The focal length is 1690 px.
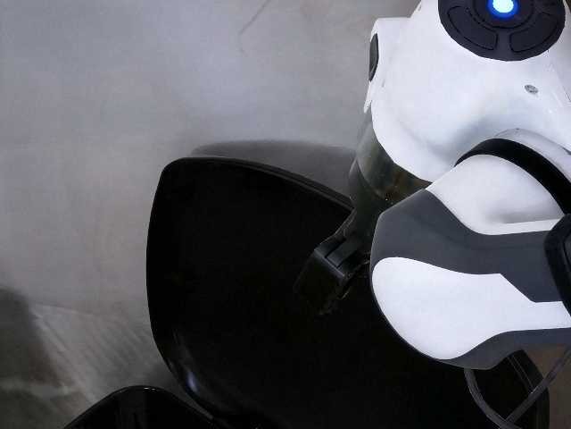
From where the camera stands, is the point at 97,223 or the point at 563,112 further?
the point at 97,223

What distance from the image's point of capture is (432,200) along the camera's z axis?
0.888 meters

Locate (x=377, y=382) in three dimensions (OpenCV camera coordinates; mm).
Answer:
(79, 143, 1447)

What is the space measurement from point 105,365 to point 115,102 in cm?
40.7

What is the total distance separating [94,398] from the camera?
1.816m

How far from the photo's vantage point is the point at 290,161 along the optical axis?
146.3 centimetres

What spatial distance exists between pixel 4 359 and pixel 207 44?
559mm

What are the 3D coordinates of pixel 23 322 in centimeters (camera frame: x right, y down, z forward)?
(-26.7, 11.0, 172.6)

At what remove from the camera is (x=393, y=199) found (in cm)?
102.7

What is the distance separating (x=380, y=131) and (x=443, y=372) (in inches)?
17.02

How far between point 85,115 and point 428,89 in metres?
0.599

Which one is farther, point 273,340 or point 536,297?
point 273,340

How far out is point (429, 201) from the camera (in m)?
0.888

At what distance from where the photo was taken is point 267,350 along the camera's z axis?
1515 millimetres

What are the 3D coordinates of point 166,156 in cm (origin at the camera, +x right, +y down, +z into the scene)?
(-10.5, -5.1, 148.8)

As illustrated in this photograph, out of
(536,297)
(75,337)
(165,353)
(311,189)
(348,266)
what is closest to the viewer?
(536,297)

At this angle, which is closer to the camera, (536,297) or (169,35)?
(536,297)

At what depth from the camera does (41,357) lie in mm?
1772

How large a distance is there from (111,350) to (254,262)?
1.057 feet

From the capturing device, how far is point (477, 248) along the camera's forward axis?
840 mm

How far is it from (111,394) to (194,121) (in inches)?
11.02

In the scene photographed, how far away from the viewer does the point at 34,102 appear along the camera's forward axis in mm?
1463

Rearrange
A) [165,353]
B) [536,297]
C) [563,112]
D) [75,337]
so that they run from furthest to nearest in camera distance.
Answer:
[75,337] > [165,353] > [563,112] > [536,297]
